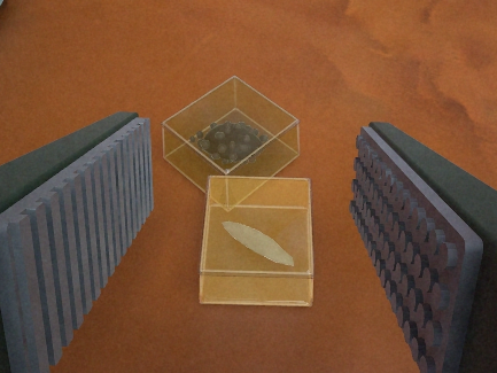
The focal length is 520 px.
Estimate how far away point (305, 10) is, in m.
0.20
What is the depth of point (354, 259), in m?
0.14
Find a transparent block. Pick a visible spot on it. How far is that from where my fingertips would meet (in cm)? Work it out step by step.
Where the fingertips would meet: at (252, 167), depth ≈ 12.2 cm
Transparent block: at (256, 243), depth ≈ 12.5 cm
Ahead = object depth - fingertip depth = 12.5 - 12.2 = 0.3 cm
Right of the fingertips ≈ 0.1 cm
Down from the fingertips ≈ 1.8 cm
Straight-line distance = √(ahead² + right² + down²) = √(0.3² + 0.1² + 1.8²) = 1.8 cm
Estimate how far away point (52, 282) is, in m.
0.07
